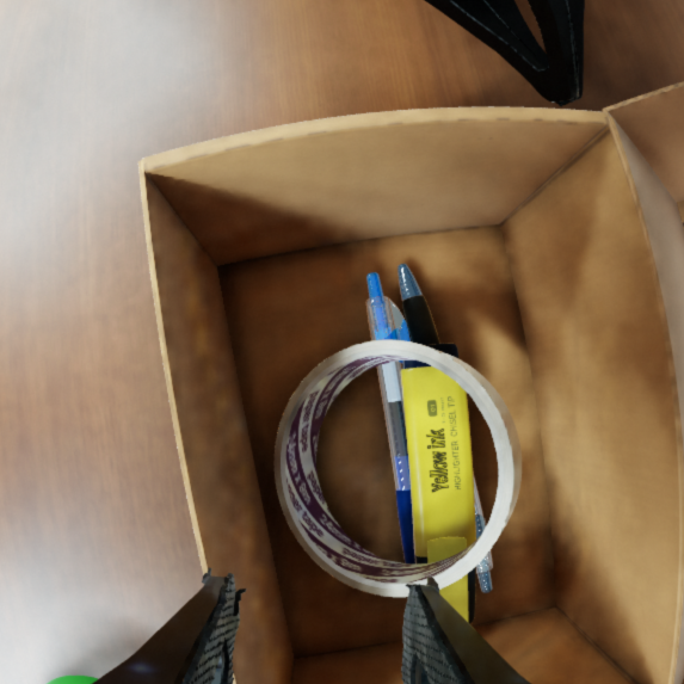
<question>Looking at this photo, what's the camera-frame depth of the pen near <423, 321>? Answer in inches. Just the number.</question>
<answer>8</answer>
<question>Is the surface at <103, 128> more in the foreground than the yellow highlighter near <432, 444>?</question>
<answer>no</answer>
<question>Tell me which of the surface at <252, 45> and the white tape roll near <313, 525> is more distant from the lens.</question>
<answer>surface at <252, 45></answer>
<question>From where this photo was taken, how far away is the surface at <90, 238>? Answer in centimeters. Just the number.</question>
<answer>22</answer>
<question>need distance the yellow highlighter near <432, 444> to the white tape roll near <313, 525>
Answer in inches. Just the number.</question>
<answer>2</answer>
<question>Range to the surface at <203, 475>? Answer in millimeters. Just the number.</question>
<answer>124</answer>
